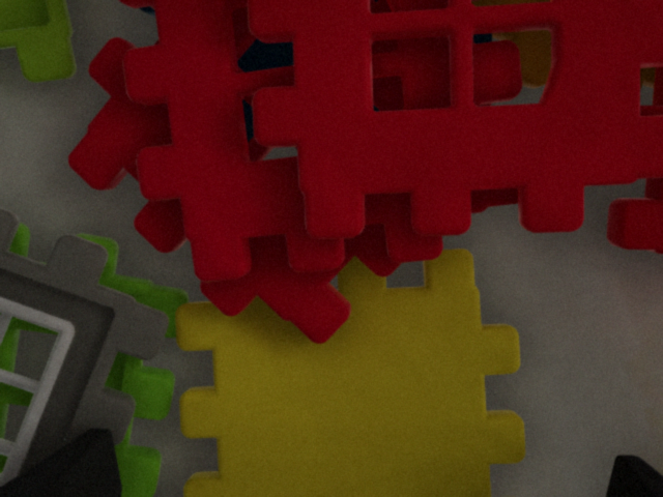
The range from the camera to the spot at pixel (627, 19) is 0.089 m.
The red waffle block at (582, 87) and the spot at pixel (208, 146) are 0.051 m apart.
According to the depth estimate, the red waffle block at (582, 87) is 0.091 m from the camera.
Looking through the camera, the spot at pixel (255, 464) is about 0.117 m away.
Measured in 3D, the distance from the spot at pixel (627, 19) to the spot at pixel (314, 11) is 0.039 m.
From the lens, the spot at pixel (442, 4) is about 0.097 m away.
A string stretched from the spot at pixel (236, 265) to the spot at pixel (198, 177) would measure 0.014 m.
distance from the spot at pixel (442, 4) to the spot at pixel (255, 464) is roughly 0.076 m
